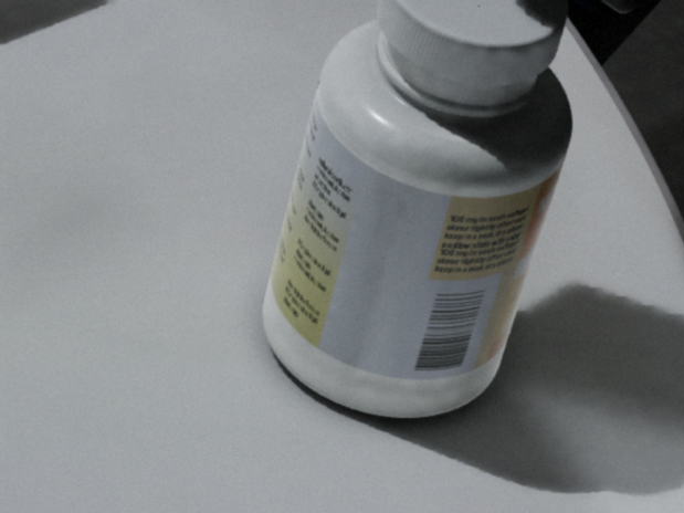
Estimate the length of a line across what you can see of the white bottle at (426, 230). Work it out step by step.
Real size ≈ 5.6 cm
Endpoints: (290, 193), (532, 260)
Apparent size = √((532 - 290)² + (260 - 193)²) = 251 px
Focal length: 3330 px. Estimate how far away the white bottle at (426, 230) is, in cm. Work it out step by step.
Depth = focal length · real size / apparent size = 3330 · 5.6 / 251 = 74.3 cm
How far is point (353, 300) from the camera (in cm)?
74.3
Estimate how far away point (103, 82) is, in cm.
83.7
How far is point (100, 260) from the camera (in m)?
0.785
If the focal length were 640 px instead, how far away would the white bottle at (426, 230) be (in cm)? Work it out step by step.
Depth = focal length · real size / apparent size = 640 · 5.6 / 251 = 14.3 cm
